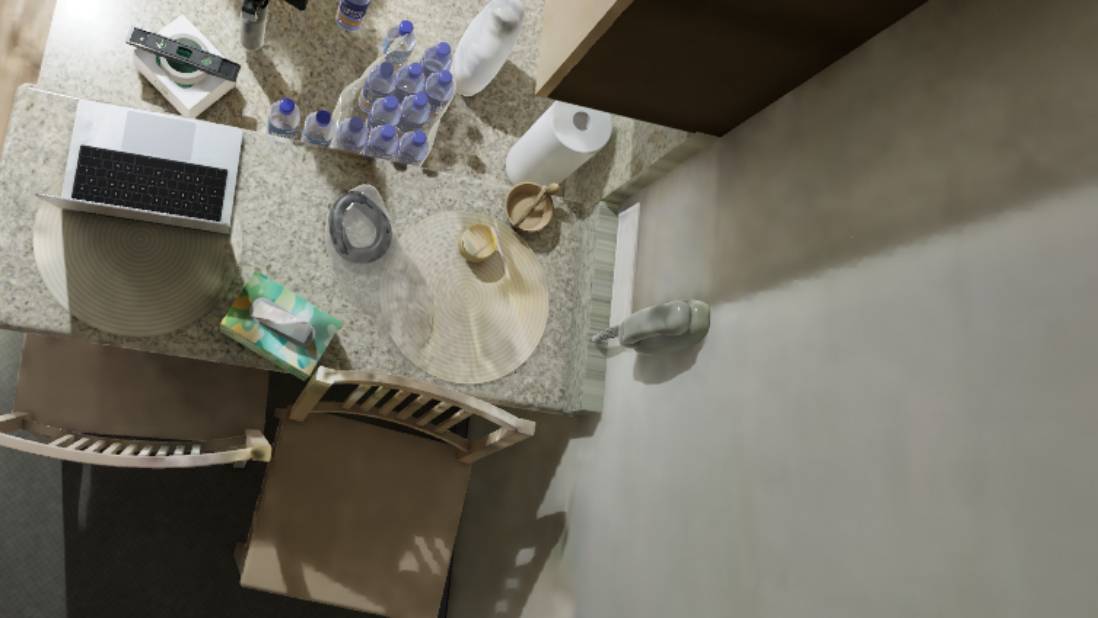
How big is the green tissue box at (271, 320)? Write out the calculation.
True size ≈ 18.8 cm
Opposite edges: (236, 299), (323, 352)
Size in the image = sqrt((323 - 236)^2 + (352 - 299)^2) = 102 px
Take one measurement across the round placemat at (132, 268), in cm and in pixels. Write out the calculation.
True size ≈ 35.9 cm
Opposite edges: (38, 266), (235, 272)
Size in the image = sqrt((235 - 38)^2 + (272 - 266)^2) = 197 px
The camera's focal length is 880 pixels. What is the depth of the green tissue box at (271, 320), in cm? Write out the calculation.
Depth = focal length * true size / size in the image = 880 * 18.8 / 102 = 162.2 cm
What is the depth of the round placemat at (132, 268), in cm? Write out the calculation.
Depth = focal length * true size / size in the image = 880 * 35.9 / 197 = 160.4 cm
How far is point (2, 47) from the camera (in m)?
2.628
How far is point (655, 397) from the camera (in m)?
1.569
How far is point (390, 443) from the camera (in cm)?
204.7
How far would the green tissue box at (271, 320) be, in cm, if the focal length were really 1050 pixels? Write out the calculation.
Depth = focal length * true size / size in the image = 1050 * 18.8 / 102 = 193.5 cm
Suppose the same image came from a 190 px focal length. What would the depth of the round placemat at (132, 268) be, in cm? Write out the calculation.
Depth = focal length * true size / size in the image = 190 * 35.9 / 197 = 34.6 cm
